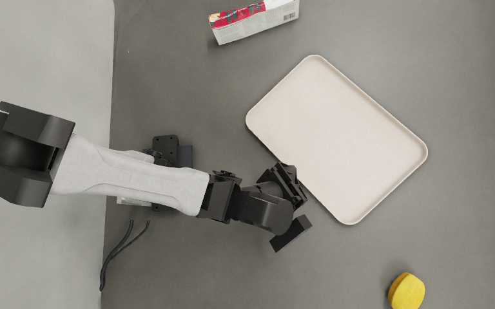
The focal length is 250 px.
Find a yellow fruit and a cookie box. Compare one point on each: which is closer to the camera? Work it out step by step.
Yellow fruit: pixel (403, 288), depth ≈ 51.5 cm
Cookie box: pixel (250, 24), depth ≈ 67.7 cm
Depths: 51.5 < 67.7
Closer: yellow fruit
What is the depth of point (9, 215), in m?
0.47
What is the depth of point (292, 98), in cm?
65.9
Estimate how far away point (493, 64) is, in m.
0.59
